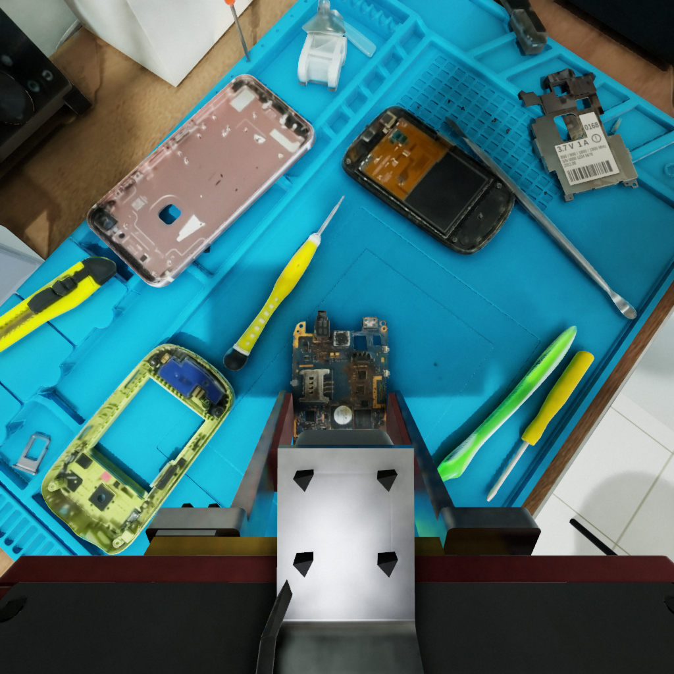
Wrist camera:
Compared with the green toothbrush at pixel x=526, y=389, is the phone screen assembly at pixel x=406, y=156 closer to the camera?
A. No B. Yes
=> A
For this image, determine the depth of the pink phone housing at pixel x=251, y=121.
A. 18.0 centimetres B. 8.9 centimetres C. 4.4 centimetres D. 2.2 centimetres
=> A
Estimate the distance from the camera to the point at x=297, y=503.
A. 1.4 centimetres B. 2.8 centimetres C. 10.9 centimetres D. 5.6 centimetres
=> D
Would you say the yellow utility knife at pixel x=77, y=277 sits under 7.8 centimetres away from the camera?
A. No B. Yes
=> A
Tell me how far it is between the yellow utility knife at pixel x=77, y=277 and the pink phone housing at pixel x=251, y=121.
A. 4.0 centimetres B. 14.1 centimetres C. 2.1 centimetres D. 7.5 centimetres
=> B
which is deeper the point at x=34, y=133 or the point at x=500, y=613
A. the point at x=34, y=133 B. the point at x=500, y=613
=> A
